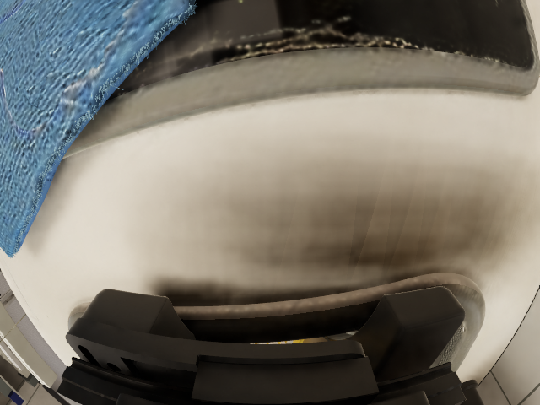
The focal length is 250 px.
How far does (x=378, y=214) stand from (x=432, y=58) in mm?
37

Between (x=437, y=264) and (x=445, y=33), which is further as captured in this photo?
(x=437, y=264)

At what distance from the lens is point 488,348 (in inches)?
3.00

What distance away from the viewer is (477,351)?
0.076 meters

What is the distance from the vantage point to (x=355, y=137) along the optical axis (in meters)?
0.048

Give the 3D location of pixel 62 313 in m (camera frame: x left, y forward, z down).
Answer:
(0.092, 0.074, 0.049)

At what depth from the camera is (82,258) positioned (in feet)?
0.203

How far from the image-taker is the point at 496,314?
67mm

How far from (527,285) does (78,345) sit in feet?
0.522

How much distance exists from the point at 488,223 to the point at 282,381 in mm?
70

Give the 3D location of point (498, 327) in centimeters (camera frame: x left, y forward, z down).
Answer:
(-11.0, 7.1, 6.0)

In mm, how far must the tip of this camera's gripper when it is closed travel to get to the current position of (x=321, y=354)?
126

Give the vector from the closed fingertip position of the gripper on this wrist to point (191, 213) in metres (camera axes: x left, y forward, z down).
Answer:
(0.018, -0.092, -0.078)

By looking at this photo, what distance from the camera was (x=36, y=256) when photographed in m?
0.064

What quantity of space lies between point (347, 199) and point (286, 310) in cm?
3.2

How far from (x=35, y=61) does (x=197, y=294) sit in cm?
7.5

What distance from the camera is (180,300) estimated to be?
6.4 cm

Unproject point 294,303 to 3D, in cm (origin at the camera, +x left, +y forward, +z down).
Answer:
(-0.6, 6.1, 2.7)

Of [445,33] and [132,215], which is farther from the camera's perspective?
[132,215]

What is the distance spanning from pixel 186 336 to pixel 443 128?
0.082 m

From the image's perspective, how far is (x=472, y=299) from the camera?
0.186 ft

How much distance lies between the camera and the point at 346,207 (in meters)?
0.053

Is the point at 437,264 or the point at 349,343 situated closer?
the point at 349,343

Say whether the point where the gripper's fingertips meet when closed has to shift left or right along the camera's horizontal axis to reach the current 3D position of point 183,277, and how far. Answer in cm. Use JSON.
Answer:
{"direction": "left", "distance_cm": 2.3}
